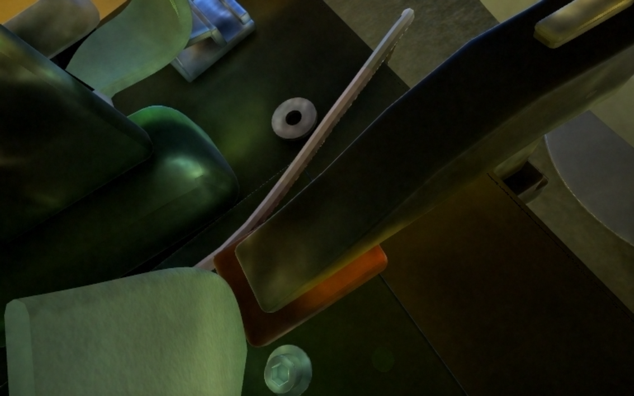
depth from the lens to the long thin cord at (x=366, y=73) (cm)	10.7
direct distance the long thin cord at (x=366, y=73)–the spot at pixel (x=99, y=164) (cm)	8.8
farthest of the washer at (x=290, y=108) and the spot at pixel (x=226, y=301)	washer at (x=290, y=108)
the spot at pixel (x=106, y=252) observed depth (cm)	10.8
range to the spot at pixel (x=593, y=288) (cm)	9.1
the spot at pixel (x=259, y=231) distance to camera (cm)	9.0
